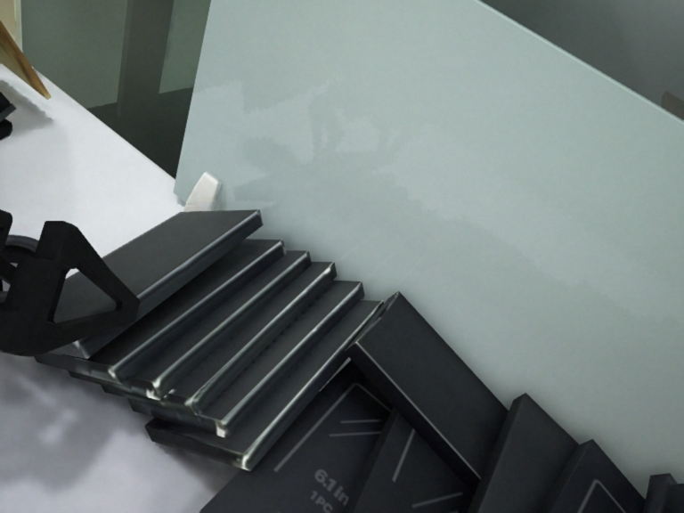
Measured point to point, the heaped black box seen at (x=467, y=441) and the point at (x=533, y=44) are 26.4 cm apart.
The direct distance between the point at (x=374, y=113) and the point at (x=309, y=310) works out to 16.3 cm.
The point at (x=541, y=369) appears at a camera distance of 38.0 cm.
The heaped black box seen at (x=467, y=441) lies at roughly 35.1 cm from the camera.
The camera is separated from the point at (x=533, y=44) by 29.1 cm.
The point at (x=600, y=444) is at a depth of 38.1 cm.
